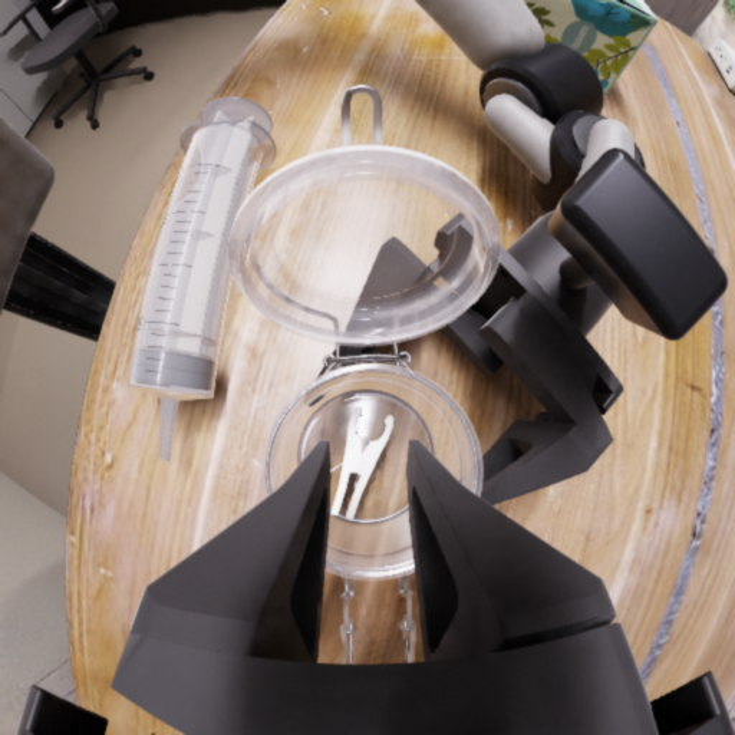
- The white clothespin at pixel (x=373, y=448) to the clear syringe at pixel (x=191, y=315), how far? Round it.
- about 11 cm
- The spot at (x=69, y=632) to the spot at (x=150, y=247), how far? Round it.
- about 31 cm
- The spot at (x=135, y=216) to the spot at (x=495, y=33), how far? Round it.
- about 145 cm
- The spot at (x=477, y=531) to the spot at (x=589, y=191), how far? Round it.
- about 7 cm
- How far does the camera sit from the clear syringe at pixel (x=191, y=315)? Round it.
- about 17 cm
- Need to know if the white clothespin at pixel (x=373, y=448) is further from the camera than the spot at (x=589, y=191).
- yes
